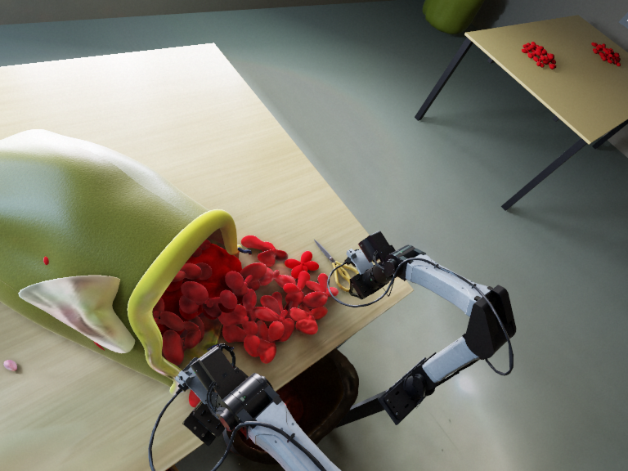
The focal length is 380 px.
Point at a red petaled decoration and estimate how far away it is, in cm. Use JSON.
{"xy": [199, 293], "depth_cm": 90.8}
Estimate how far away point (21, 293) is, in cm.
72.4
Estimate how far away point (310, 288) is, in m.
1.15
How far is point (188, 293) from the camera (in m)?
0.89
